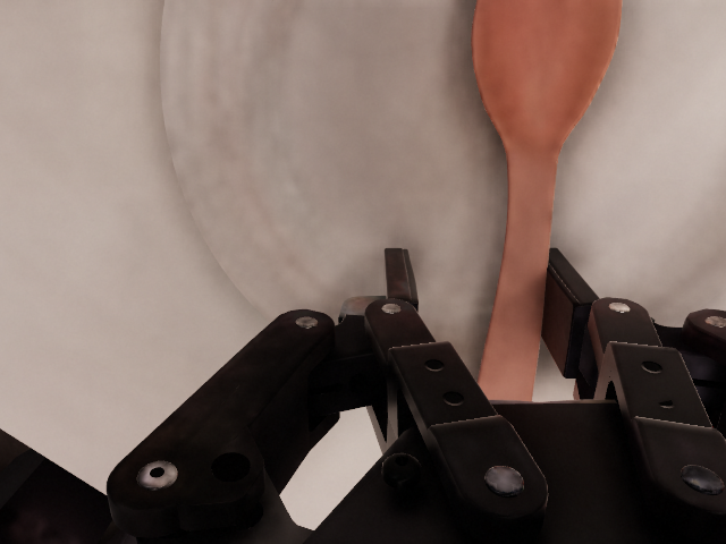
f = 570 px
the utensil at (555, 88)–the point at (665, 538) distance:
10.9 cm
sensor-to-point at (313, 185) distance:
17.2 cm
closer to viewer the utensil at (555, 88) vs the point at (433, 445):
the point at (433, 445)
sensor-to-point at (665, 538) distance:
7.4 cm
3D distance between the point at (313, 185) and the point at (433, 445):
10.6 cm
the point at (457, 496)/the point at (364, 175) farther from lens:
the point at (364, 175)
